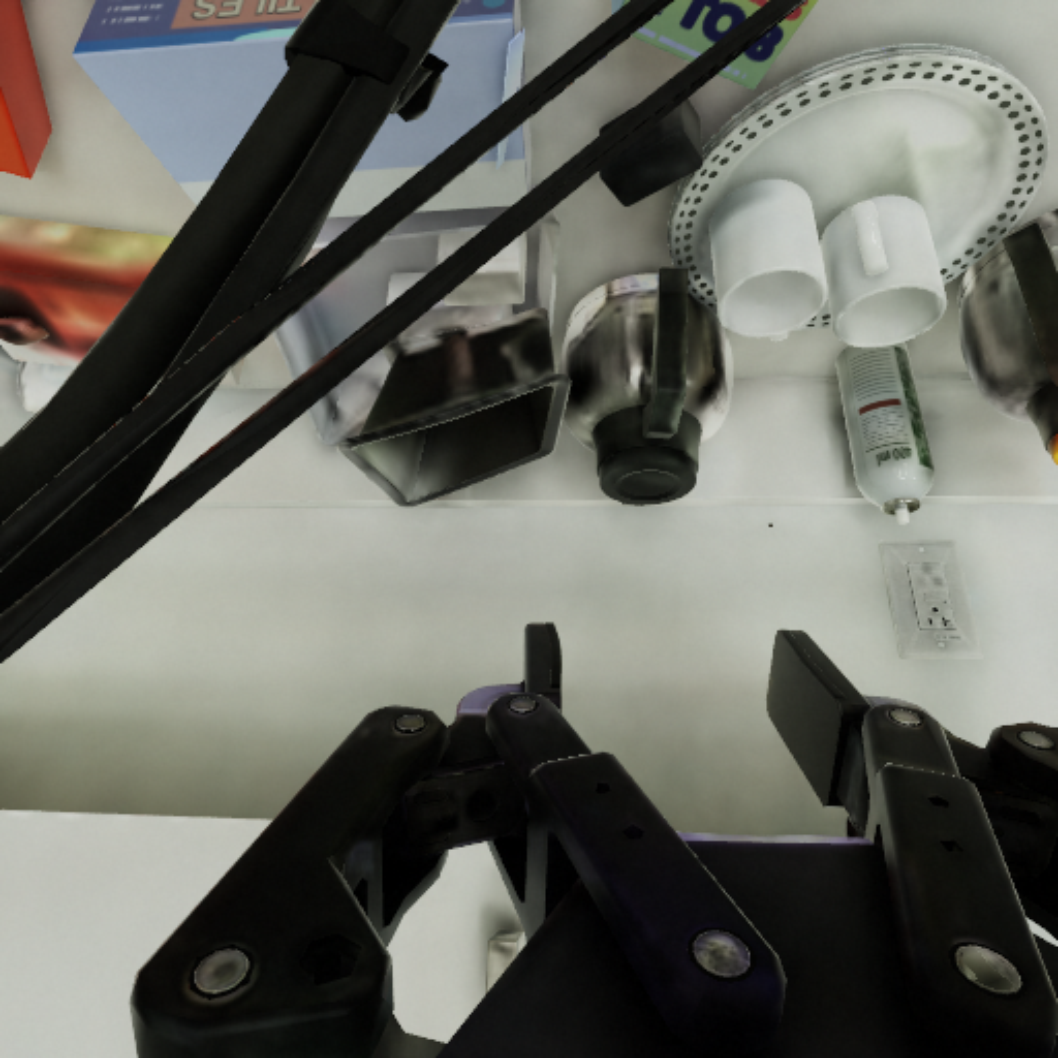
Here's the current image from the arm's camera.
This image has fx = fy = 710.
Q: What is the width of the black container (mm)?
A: 199
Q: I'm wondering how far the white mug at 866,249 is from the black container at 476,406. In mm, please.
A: 302
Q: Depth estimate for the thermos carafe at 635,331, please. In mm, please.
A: 612
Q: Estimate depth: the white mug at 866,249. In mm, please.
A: 489
